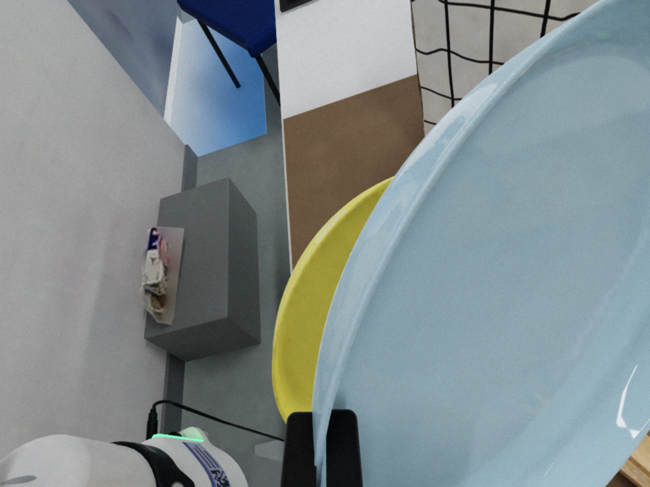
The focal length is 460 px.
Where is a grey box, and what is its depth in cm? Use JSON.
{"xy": [205, 280], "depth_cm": 125.0}
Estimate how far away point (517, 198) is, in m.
0.116
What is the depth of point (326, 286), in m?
0.240
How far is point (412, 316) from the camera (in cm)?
11.0
